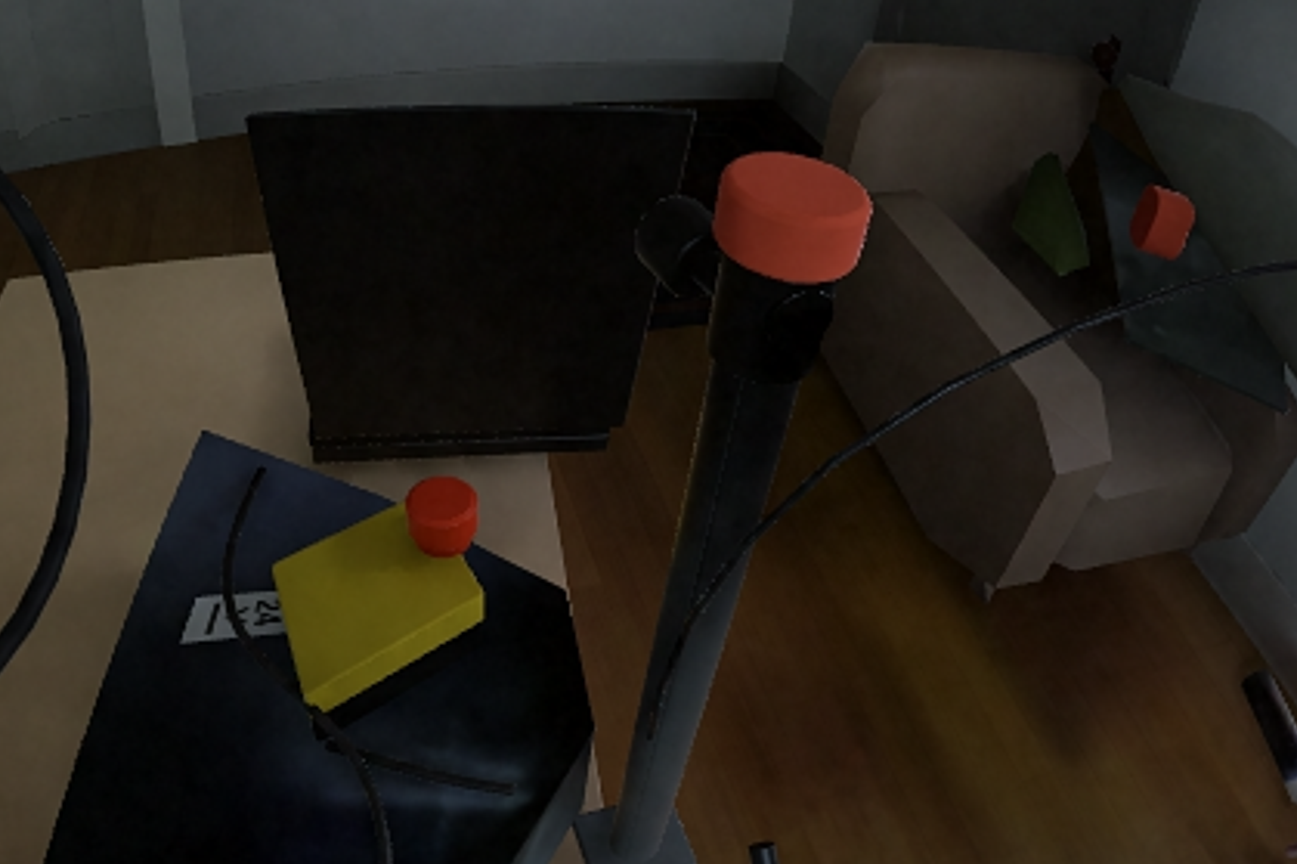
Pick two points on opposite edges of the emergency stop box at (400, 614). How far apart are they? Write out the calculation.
Physical size ≈ 9.4 cm
Endpoints: (351, 526), (434, 674)
Size in the image = √((434 - 351)² + (674 - 526)²) = 170 px
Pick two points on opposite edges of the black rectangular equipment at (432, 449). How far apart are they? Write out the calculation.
Physical size ≈ 26.1 cm
Endpoints: (312, 455), (609, 442)
Size in the image = √((609 - 312)² + (455 - 442)²) = 297 px
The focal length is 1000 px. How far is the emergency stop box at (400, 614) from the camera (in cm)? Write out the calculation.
Depth = focal length · physical size / size in the image = 1000 · 9.4 / 170 = 55.3 cm
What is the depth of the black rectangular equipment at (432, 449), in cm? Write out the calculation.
Depth = focal length · physical size / size in the image = 1000 · 26.1 / 297 = 87.9 cm
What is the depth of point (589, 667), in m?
1.611
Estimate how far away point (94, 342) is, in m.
0.963
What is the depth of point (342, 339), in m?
0.706
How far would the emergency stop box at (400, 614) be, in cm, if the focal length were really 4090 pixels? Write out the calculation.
Depth = focal length · physical size / size in the image = 4090 · 9.4 / 170 = 226.2 cm
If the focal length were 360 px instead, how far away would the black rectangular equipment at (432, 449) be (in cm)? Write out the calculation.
Depth = focal length · physical size / size in the image = 360 · 26.1 / 297 = 31.6 cm
